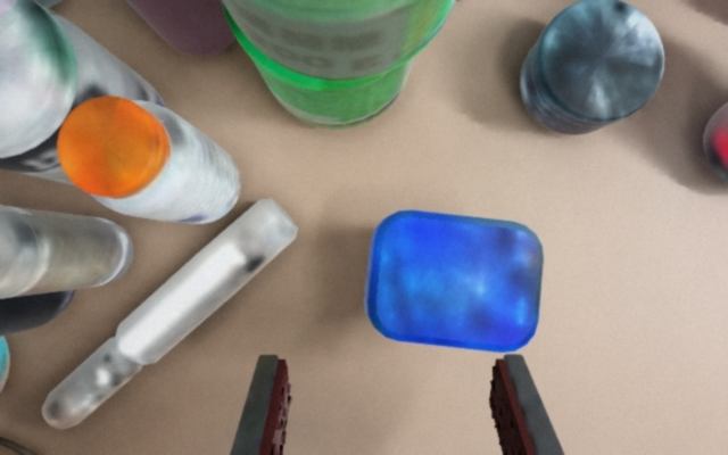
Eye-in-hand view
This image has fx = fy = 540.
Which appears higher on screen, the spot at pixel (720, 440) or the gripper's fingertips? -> the gripper's fingertips
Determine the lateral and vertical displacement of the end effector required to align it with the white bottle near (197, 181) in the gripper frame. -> 73 mm to the left; 25 mm up
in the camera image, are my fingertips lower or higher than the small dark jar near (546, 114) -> lower
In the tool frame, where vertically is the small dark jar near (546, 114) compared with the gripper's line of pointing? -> 33 mm up
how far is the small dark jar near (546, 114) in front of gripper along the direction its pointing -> about 149 mm
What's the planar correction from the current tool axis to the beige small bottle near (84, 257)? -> 130 mm to the left; 13 mm down
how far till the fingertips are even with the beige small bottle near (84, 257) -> about 87 mm
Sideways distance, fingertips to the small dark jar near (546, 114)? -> 84 mm to the right
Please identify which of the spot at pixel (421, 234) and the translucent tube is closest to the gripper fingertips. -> the spot at pixel (421, 234)
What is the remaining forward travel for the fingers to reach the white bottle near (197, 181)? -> about 82 mm
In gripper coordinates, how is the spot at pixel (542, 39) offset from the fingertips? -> 76 mm to the right; 69 mm up; 148 mm forward
